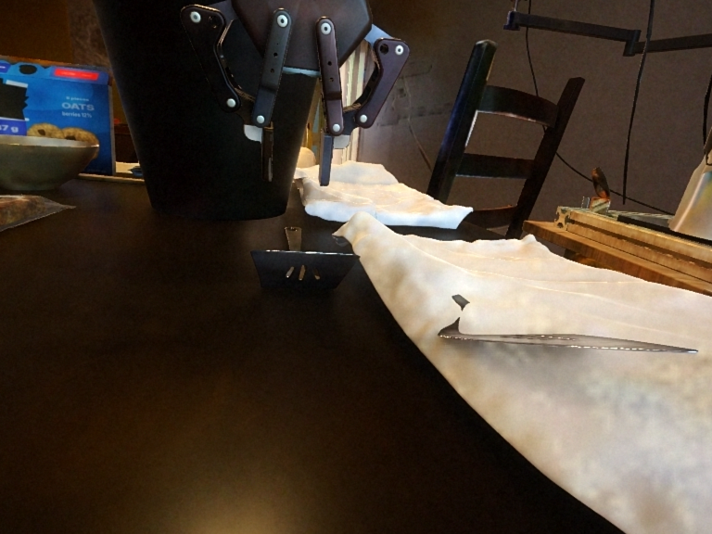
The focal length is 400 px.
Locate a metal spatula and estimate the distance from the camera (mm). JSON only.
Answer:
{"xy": [265, 266], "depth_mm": 220}

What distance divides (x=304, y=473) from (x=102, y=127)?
73.6 centimetres

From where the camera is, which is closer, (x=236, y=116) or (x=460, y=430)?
(x=460, y=430)

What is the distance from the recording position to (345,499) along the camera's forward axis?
126 millimetres

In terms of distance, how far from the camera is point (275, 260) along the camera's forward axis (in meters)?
0.21

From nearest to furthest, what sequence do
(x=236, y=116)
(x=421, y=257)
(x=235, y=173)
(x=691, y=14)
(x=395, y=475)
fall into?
(x=395, y=475) → (x=421, y=257) → (x=236, y=116) → (x=235, y=173) → (x=691, y=14)

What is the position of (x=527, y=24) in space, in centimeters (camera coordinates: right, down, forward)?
(43.1, -60.6, 98.4)

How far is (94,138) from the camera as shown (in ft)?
2.23

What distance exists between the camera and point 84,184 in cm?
62.0

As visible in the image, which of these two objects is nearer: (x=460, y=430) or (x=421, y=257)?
(x=460, y=430)

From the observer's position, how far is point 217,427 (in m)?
0.15

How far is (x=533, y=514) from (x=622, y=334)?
0.11 metres

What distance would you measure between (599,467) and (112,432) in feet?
0.53

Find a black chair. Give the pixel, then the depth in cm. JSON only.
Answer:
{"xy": [536, 107], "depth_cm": 84.9}

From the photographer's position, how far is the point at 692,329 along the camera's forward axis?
0.20m

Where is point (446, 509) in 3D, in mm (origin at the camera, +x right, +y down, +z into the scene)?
(29, 76, 125)

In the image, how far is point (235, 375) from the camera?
18.4 centimetres

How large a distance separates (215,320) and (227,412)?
8.4 cm

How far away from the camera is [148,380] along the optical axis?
0.18 metres
